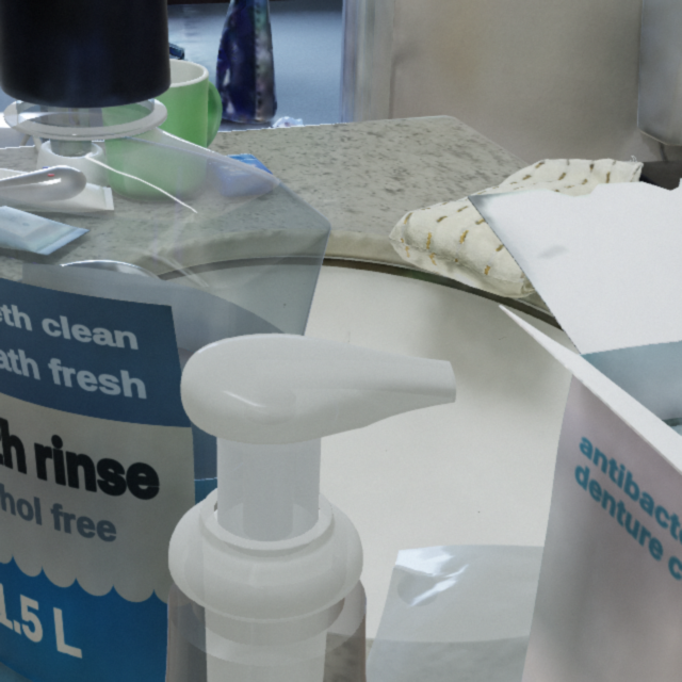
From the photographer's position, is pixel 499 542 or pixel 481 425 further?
pixel 481 425

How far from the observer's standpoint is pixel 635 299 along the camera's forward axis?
35.3cm

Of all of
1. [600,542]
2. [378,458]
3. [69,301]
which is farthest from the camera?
[378,458]

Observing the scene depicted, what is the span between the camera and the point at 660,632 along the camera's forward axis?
12.28 inches

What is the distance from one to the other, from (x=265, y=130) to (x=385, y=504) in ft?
1.304

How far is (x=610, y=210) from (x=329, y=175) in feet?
1.888

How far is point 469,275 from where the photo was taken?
2.453 feet

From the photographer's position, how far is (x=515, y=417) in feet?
2.610

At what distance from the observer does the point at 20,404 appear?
319 mm

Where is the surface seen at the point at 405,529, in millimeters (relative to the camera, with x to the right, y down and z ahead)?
(39, 114, 746)

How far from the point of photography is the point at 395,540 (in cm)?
73.7

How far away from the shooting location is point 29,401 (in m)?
0.317

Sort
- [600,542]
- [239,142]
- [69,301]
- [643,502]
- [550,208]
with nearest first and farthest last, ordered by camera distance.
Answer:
[69,301]
[643,502]
[600,542]
[550,208]
[239,142]

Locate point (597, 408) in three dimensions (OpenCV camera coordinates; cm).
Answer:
(6.8, 1.8, 32.6)

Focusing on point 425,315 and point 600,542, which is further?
point 425,315

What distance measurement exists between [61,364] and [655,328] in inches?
6.44

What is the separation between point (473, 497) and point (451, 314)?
13.6 centimetres

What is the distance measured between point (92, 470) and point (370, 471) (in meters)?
0.485

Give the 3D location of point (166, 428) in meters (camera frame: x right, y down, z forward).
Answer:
(-0.044, 0.022, 0.310)

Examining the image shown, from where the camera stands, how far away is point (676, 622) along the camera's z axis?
30.5cm

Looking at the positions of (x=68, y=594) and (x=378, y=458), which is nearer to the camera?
(x=68, y=594)

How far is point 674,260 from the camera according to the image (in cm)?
36.9

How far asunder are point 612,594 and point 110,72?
18.7 centimetres
